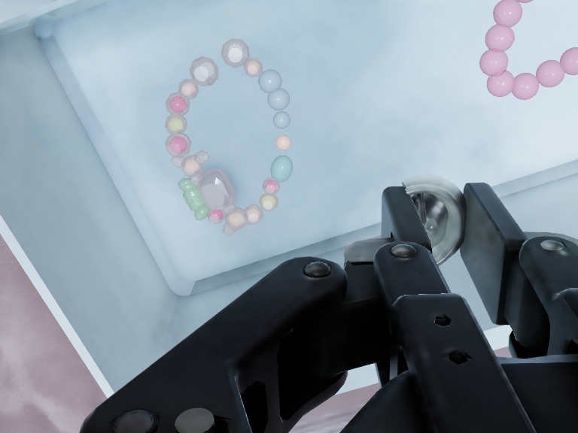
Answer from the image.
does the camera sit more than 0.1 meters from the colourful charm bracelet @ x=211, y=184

yep

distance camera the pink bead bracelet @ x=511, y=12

approximately 0.260 meters

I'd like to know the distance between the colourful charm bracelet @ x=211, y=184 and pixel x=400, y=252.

approximately 0.184 meters

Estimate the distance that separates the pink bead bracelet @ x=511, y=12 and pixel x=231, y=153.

approximately 0.140 meters

